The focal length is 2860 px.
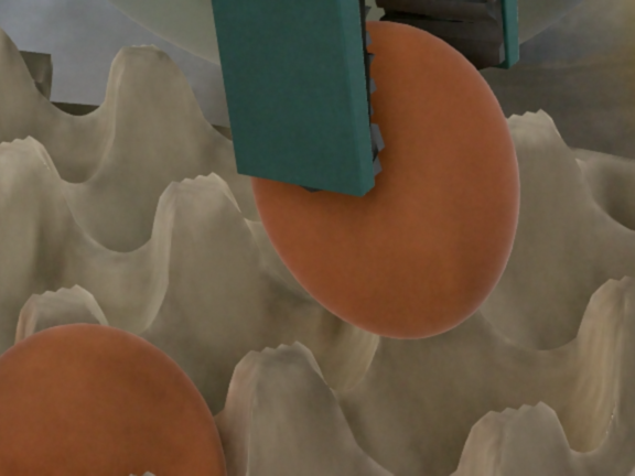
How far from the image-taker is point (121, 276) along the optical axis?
0.599 metres

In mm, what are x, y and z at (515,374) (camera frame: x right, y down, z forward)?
(38, 26, 552)

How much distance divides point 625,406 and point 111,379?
0.095 meters

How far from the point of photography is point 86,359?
0.504 metres

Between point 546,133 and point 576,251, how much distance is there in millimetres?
25

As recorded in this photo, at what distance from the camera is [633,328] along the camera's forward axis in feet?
1.717

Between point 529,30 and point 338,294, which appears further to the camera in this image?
point 529,30

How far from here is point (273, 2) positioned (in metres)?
0.454

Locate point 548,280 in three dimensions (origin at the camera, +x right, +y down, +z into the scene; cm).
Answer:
(4.7, 0.9, 58.9)

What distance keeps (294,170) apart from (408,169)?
1.9 cm

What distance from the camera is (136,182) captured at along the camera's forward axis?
25.12 inches

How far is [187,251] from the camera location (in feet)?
1.884

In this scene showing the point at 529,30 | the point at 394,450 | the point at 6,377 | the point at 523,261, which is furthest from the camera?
the point at 529,30

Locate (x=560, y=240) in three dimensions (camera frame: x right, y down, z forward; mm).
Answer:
(50, 1, 589)

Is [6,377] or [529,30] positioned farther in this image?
[529,30]

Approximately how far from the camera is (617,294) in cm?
52.6

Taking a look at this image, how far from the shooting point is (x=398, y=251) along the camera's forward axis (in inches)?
18.81

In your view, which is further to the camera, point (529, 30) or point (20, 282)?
point (529, 30)

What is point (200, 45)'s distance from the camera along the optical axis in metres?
0.682

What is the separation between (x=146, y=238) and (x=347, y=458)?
0.133m

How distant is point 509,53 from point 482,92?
0.063 feet

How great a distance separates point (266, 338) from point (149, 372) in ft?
0.246

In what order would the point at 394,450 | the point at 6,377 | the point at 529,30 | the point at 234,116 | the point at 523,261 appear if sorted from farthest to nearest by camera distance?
the point at 529,30
the point at 523,261
the point at 394,450
the point at 6,377
the point at 234,116
